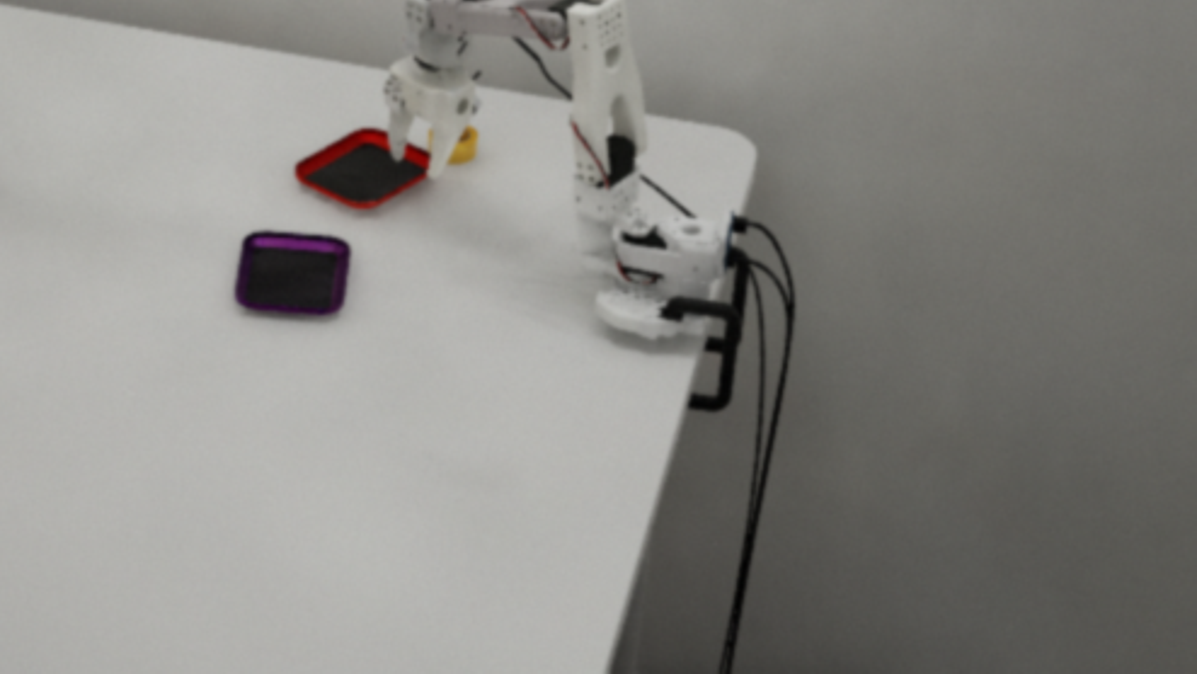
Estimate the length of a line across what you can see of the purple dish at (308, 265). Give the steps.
Actual span ≈ 8.8 cm
Edge pixels: (237, 268), (346, 277)
Span in the image = √((346 - 237)² + (277 - 268)²) = 109 px
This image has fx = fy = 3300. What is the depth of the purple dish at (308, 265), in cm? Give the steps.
Distance from the camera = focal length × actual span / span in the image = 3300 × 8.8 / 109 = 266.4 cm
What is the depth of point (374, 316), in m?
2.61
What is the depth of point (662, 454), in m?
2.47
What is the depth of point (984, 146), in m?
2.90
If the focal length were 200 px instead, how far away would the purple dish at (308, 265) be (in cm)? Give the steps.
Distance from the camera = focal length × actual span / span in the image = 200 × 8.8 / 109 = 16.1 cm
